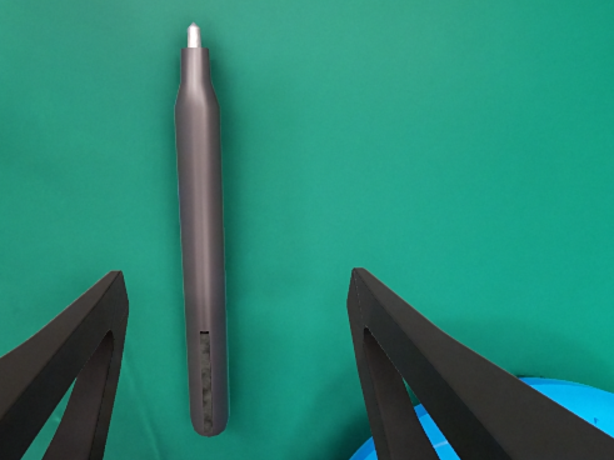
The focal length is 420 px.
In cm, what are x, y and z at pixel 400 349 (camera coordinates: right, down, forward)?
(1.5, 2.1, 8.6)

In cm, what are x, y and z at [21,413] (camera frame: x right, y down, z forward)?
(-4.2, 2.6, 5.8)

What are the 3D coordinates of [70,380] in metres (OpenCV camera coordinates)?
(-0.045, 0.027, 0.074)

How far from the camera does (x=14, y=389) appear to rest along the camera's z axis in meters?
0.06

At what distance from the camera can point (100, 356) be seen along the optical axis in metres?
0.10

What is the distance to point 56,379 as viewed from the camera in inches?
2.71

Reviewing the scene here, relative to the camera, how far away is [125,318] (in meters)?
0.11

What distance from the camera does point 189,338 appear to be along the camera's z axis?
0.476 feet

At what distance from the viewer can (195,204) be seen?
129 mm

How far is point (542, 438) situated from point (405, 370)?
2.6 centimetres

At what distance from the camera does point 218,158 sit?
0.13 m

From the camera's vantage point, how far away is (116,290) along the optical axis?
0.10 metres

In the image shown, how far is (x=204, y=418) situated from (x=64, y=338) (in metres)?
0.09

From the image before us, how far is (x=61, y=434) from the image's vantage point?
0.09m

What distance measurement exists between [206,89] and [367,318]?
0.08 m
